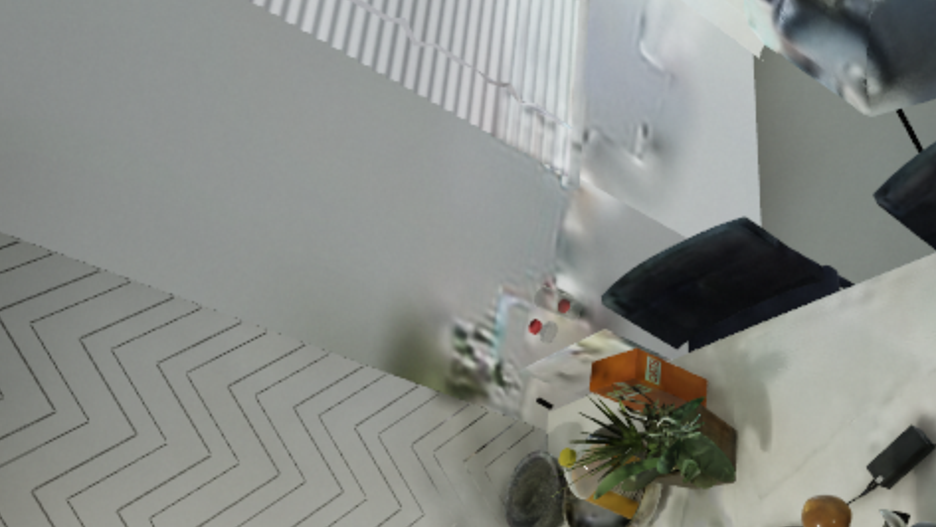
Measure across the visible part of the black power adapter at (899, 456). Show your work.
True size: about 11.5 cm
Edges: (874, 480), (925, 434)
Size in the image = sqrt((925 - 874)^2 + (480 - 434)^2) = 69 px
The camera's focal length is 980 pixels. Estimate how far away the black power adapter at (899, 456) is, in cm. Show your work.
Depth = focal length * true size / size in the image = 980 * 11.5 / 69 = 163.3 cm
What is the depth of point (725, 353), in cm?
211.1
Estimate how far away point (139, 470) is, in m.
1.837
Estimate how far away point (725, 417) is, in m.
2.048
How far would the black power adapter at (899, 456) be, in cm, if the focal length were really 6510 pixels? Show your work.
Depth = focal length * true size / size in the image = 6510 * 11.5 / 69 = 1085.0 cm
